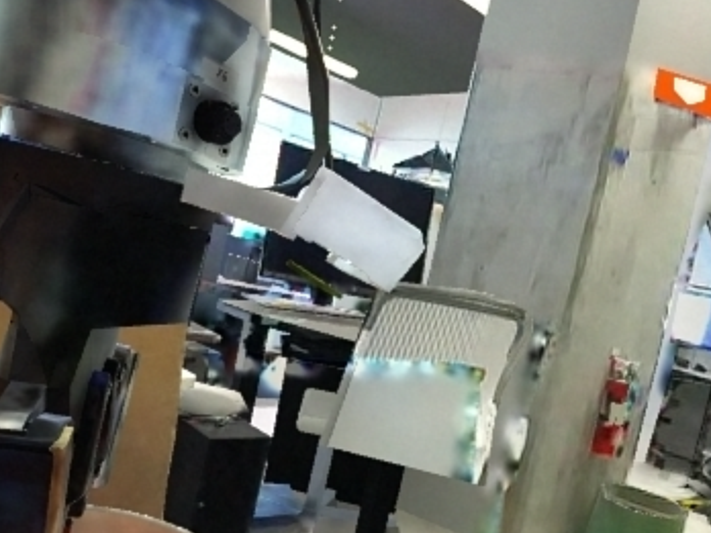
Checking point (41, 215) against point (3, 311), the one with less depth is point (41, 215).
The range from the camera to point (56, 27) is 21.3 centimetres.
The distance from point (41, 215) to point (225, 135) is 5.8 centimetres.
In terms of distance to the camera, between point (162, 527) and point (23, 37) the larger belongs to point (162, 527).
